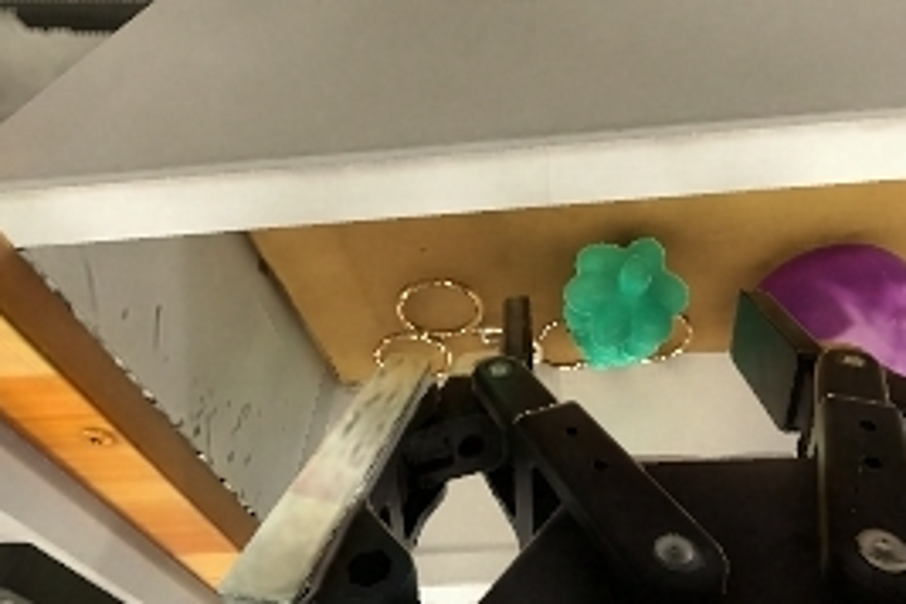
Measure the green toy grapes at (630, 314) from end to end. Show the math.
Physical size ~ 4.3 cm
Opposite edges: (595, 244), (651, 355)
Apparent size = sqrt((651 - 595)**2 + (355 - 244)**2) = 124 px
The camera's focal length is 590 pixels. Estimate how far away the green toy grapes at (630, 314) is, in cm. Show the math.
Distance from the camera = focal length * physical size / apparent size = 590 * 4.3 / 124 = 20.5 cm
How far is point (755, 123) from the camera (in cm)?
10.0
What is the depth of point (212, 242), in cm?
18.3
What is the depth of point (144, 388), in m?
0.148
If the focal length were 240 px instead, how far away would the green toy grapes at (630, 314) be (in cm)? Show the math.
Distance from the camera = focal length * physical size / apparent size = 240 * 4.3 / 124 = 8.3 cm
